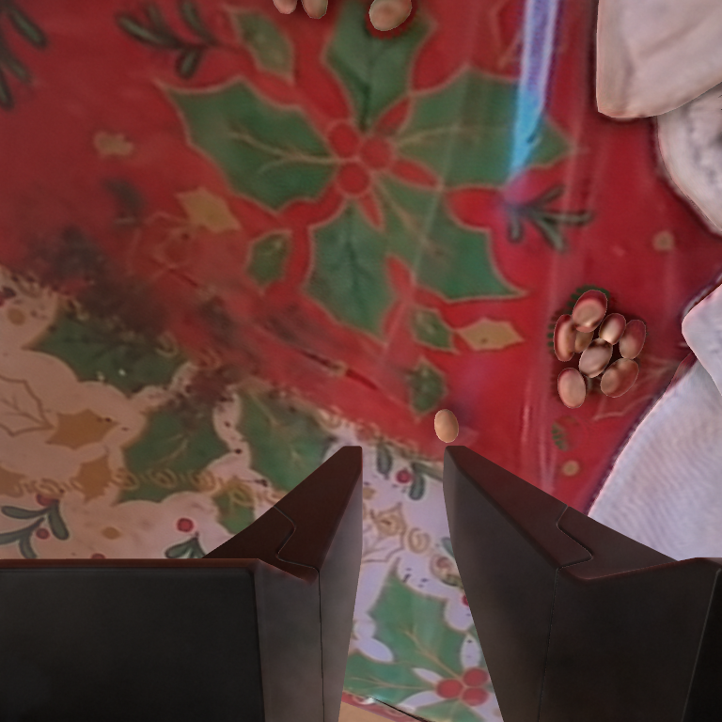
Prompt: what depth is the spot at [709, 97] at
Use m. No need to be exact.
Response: 0.11

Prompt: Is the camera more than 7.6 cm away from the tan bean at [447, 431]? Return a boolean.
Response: true

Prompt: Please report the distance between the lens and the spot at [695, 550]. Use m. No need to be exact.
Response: 0.15

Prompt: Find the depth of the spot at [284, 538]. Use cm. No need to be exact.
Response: 7

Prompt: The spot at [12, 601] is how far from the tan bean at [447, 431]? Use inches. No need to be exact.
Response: 5

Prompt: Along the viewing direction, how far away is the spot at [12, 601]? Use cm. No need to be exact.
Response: 4

